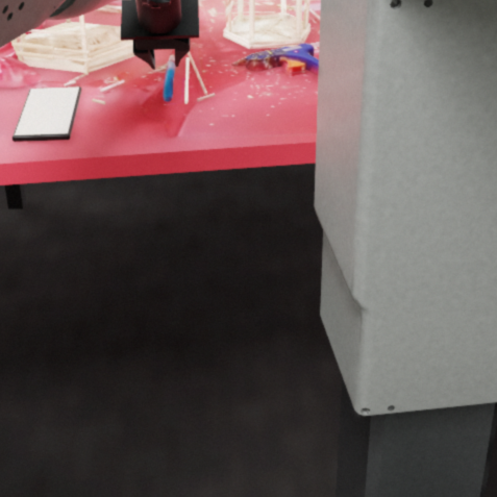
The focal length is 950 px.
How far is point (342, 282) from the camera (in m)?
0.841
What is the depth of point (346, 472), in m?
0.994
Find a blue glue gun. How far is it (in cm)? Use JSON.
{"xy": [288, 60], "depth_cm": 139.3}
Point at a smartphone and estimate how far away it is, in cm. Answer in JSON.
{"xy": [47, 103], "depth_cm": 129.1}
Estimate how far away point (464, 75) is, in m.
0.674
